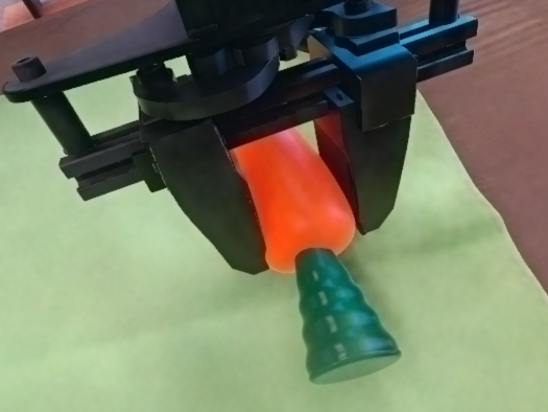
- Is distance camera to the spot at (x=373, y=382) smaller than 8 centimetres?
- No.
- So how far away from us is the spot at (x=108, y=376) in this picture? Round it. Spell it out.
- Eleven centimetres.
- With the spot at (x=158, y=103) as zero, what's the depth of the spot at (x=21, y=135)? Round it. Spell it out.
- Eleven centimetres.
